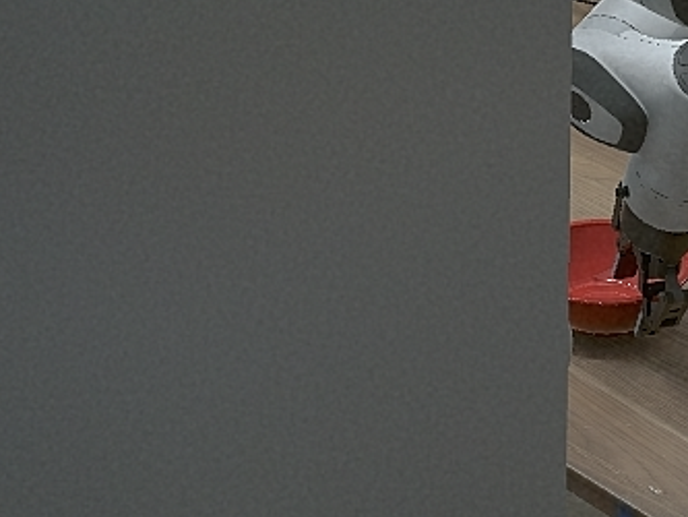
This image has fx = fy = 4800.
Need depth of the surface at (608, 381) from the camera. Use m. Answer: 4.31 m.
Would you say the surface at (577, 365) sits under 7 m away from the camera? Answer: Yes.
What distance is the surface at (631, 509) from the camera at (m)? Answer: 4.12 m.
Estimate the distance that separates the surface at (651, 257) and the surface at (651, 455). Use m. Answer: 0.18 m.
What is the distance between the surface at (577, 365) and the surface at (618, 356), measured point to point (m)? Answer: 0.04 m.
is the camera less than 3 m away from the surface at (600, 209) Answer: No.
